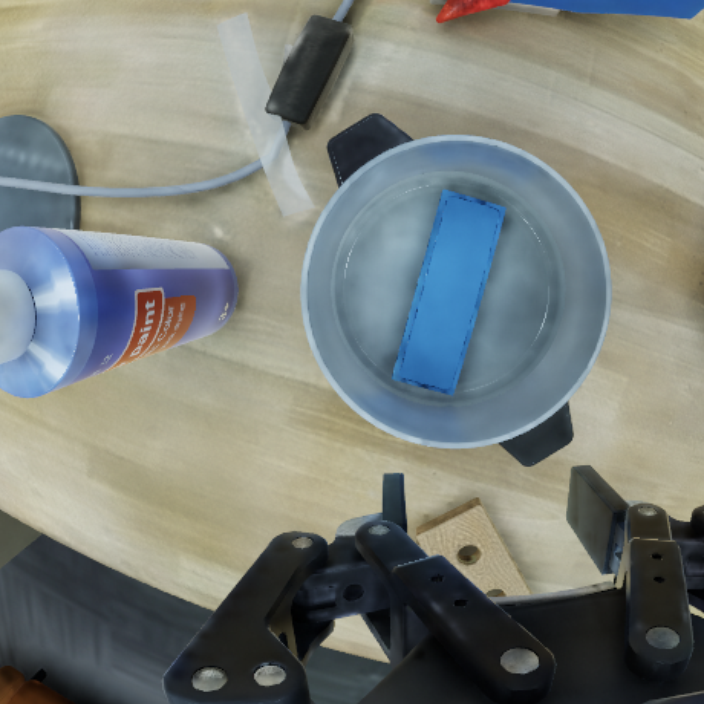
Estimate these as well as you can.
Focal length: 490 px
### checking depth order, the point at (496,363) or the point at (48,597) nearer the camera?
the point at (496,363)

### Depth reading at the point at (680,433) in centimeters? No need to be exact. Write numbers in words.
twenty-four centimetres

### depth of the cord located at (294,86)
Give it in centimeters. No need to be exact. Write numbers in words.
twenty-two centimetres

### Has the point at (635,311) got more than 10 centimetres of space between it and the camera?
yes

